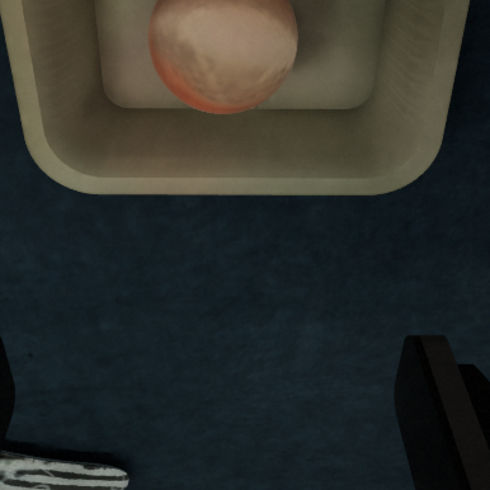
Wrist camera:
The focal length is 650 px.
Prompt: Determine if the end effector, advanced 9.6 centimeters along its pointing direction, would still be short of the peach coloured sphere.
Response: Yes

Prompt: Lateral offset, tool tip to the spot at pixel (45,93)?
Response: 7.5 centimeters left

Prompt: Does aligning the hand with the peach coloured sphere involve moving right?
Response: Yes

